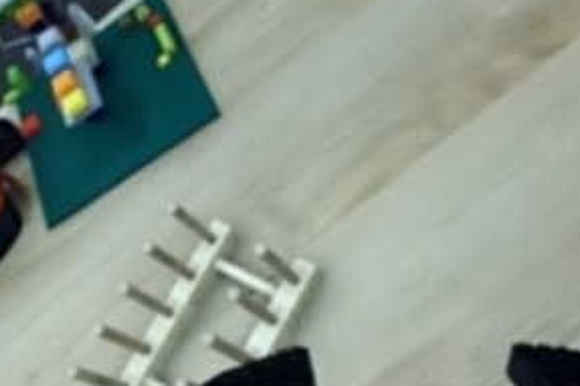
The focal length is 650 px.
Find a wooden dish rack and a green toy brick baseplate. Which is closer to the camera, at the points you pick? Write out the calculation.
Wooden dish rack: pixel (281, 320), depth ≈ 36.9 cm
Green toy brick baseplate: pixel (83, 102), depth ≈ 43.3 cm
Comparison: 36.9 < 43.3
Closer: wooden dish rack
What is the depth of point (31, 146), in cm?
54.0
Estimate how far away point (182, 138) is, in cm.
47.5
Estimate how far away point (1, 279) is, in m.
0.50
